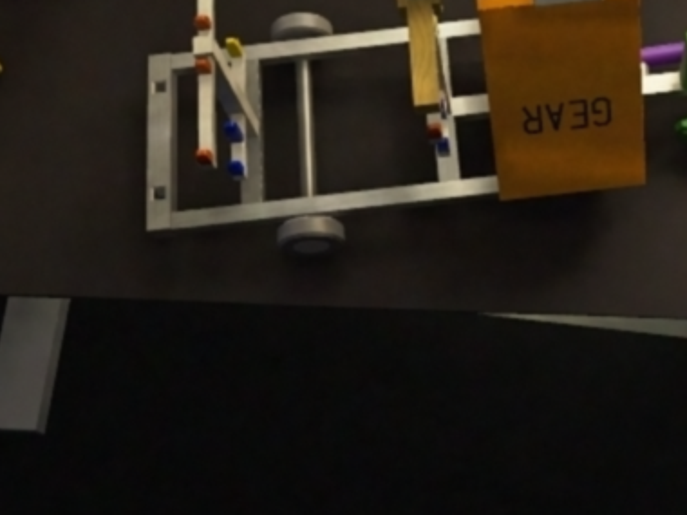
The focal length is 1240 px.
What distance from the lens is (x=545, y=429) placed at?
1.526m

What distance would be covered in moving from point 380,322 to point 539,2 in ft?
3.124

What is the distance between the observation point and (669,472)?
148.4 centimetres

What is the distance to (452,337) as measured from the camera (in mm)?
1583

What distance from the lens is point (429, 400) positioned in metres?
1.561

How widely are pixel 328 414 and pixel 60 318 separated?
37.3 centimetres

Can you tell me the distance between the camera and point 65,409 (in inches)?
64.28

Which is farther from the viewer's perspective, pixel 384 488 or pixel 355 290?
pixel 384 488

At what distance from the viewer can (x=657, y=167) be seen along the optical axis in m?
0.833

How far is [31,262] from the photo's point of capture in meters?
0.883

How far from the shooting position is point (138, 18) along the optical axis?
3.068 ft

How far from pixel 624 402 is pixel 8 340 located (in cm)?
78.6

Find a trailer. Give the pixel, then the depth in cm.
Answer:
(545, 42), 69.9 cm

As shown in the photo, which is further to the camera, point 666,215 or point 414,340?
point 414,340

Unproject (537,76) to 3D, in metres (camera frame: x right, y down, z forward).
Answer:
(0.114, -0.106, 0.714)

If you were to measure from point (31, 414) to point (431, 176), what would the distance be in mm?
906

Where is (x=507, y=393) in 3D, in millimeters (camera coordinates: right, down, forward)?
(205, 170, 1548)
